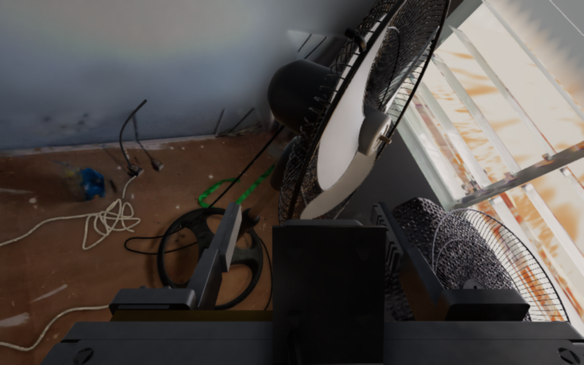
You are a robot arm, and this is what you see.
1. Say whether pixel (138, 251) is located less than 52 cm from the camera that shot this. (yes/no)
No.
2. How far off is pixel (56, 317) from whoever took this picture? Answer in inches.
About 36.0 in.
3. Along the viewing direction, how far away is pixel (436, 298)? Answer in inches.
About 4.2 in.
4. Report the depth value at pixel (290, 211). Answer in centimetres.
About 32.0 cm.
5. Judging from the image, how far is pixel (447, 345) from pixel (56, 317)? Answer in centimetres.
About 120.1 cm.
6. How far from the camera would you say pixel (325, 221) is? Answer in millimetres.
About 83 mm.
